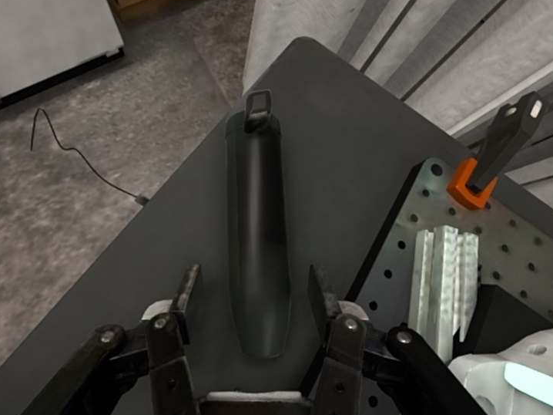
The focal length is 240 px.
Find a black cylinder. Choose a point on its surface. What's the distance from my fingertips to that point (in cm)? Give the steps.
Where the fingertips would meet: pixel (254, 274), depth ≈ 15.0 cm
Black cylinder: pixel (264, 292), depth ≈ 13.3 cm
Ahead = object depth − fingertip depth = 13.3 − 15.0 = -1.7 cm
Right of the fingertips ≈ 0.5 cm
Down from the fingertips ≈ 0.7 cm
Distance = √(ahead² + right² + down²) = √((-1.7)² + 0.5² + 0.7²) = 1.9 cm
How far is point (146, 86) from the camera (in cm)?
106.6
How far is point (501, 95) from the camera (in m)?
0.389
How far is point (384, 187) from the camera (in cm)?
20.6
